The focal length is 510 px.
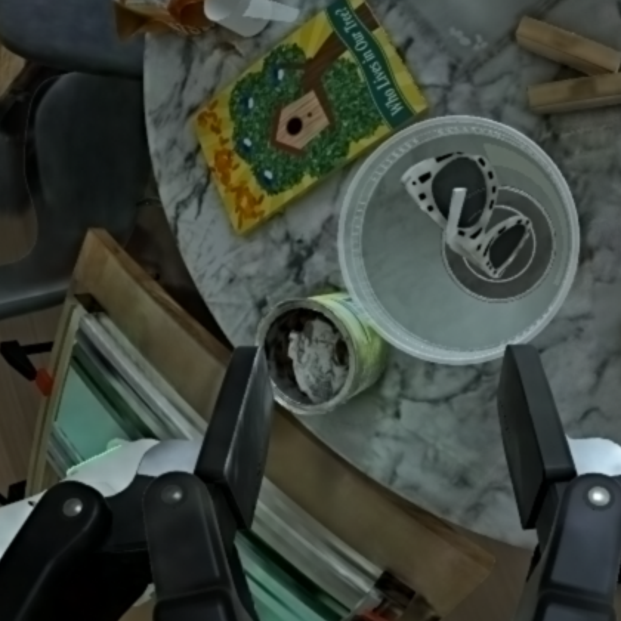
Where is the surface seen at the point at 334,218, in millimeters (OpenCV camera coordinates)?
(19, -73, 396)

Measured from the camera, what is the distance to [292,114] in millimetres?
399

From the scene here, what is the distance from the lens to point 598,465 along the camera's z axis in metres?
0.080

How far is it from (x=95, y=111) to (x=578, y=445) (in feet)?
3.671

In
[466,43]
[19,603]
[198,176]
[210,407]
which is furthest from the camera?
[210,407]

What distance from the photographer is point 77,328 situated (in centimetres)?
57.8

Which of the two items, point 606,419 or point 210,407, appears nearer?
point 606,419

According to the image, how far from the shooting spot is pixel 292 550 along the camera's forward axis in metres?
0.451

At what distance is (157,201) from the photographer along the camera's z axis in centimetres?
88.8

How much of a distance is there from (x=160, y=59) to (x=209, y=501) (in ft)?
1.710

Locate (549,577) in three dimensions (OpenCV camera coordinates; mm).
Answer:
(33, 40, 61)

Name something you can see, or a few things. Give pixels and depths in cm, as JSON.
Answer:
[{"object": "yellow book", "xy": [342, 102], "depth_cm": 37.5}, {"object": "block", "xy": [575, 49], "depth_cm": 26.7}]

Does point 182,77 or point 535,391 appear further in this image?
point 182,77

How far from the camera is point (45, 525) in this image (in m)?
0.076

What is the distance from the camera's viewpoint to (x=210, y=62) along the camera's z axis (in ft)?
1.471

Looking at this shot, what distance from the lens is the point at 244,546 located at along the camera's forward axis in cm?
47.8

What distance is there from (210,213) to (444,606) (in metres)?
0.432

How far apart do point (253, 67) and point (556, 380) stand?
1.187 feet
